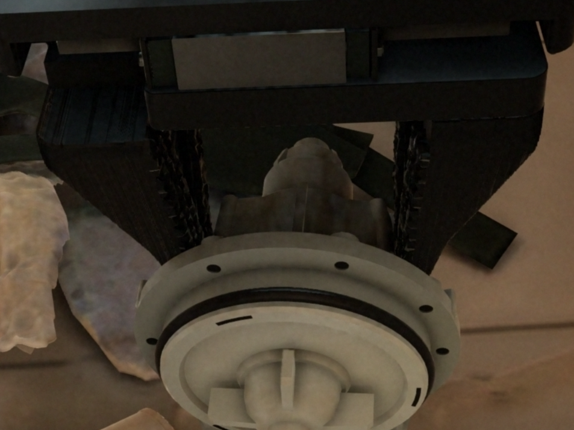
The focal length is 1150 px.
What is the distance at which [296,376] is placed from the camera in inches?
9.38

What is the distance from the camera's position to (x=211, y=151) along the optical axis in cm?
46.2

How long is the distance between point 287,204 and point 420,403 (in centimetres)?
5.3

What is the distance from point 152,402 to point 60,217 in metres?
0.074

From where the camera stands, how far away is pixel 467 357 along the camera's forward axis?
16.97 inches

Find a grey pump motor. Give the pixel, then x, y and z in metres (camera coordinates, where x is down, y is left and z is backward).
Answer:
(305, 308), at (0.018, -0.004, -0.227)

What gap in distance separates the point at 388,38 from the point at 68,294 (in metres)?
0.266

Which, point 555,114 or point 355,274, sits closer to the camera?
point 355,274

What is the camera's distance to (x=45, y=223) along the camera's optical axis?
38.9 cm

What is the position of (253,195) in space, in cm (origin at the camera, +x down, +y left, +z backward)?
(-0.8, 1.4, -47.5)

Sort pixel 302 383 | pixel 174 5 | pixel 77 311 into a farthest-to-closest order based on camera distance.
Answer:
1. pixel 77 311
2. pixel 302 383
3. pixel 174 5

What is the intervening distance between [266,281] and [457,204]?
41 mm

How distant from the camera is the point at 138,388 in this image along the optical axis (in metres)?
0.416

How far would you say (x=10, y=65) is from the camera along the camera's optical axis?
19.8 cm

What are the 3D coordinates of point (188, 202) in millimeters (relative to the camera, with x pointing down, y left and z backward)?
(-3, 21, -247)

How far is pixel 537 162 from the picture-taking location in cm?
52.3

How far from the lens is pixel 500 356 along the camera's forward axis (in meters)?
0.432

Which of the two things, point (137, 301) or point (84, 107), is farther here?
point (137, 301)
